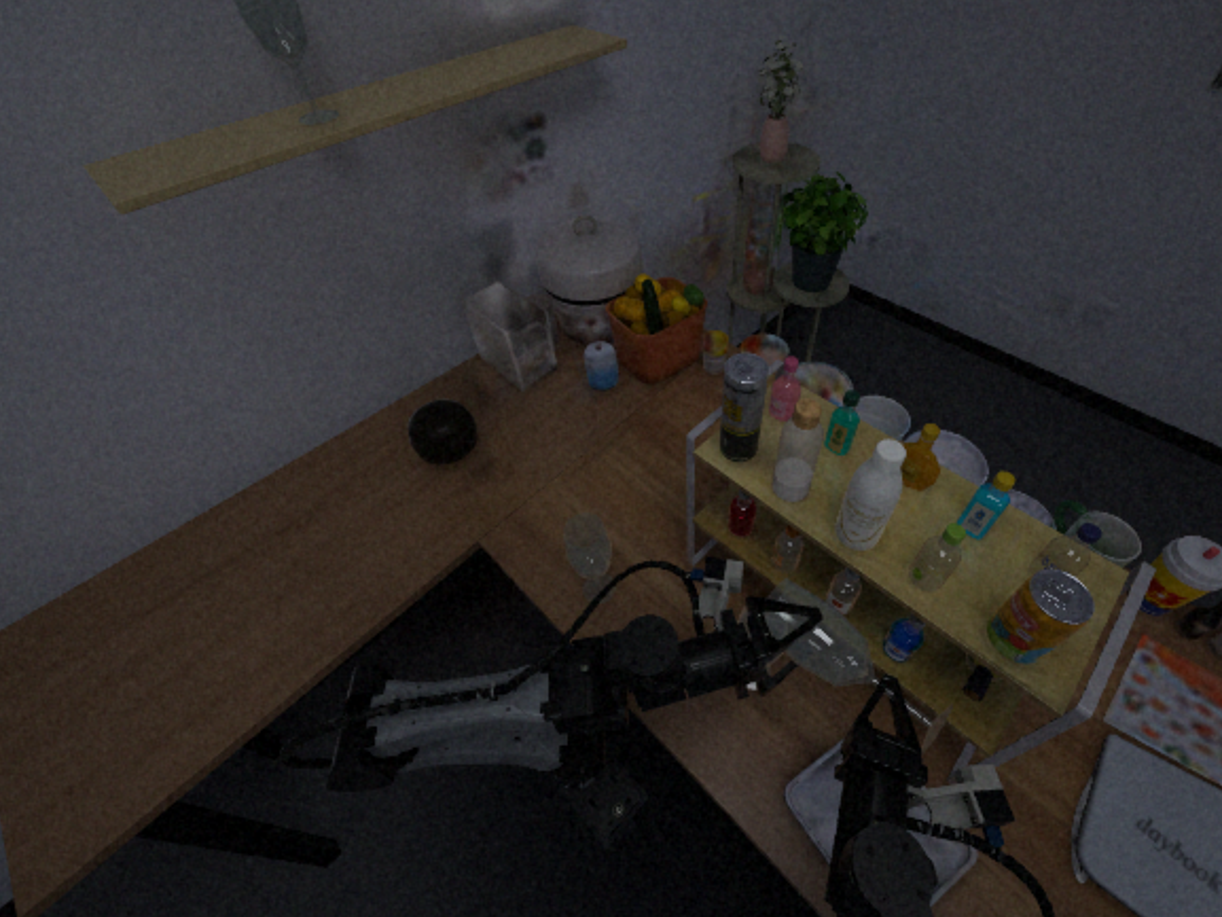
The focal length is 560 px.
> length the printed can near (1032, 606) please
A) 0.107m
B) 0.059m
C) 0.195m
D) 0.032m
A)
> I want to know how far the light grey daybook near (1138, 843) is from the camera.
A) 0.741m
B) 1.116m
A)
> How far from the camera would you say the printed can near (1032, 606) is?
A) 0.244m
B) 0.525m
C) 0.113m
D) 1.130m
B)
